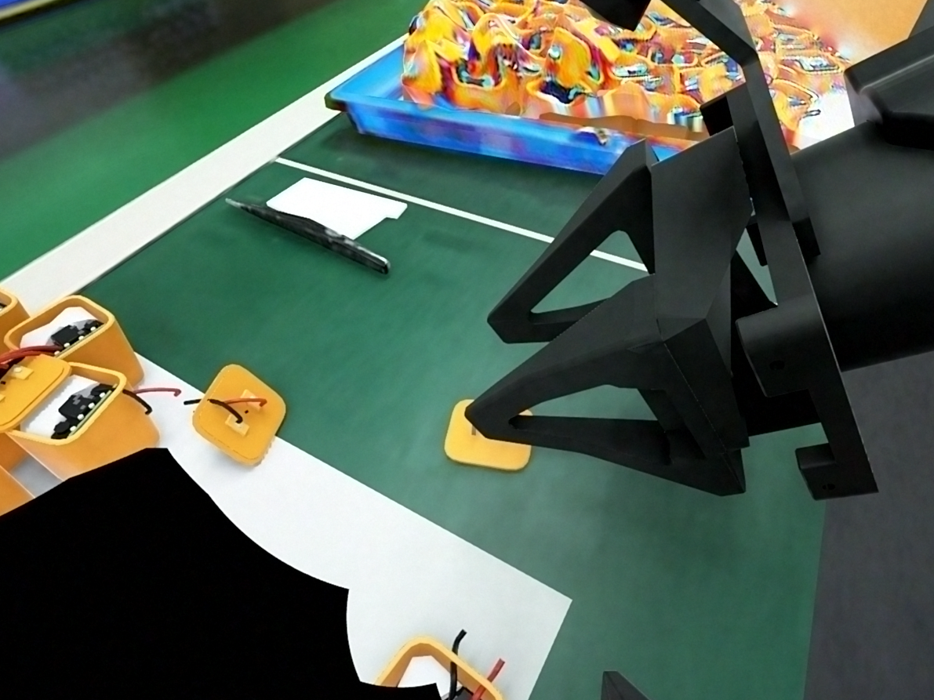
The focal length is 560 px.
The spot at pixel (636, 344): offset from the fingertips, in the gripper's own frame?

right by 41 millimeters, up by 69 millimeters, forward by 22 millimeters

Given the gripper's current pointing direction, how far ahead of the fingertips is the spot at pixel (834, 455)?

about 19 millimeters

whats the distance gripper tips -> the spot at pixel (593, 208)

about 139 millimeters

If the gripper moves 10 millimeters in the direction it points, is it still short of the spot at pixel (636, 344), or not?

yep

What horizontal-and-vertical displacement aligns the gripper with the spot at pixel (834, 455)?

right by 85 millimeters, up by 45 millimeters

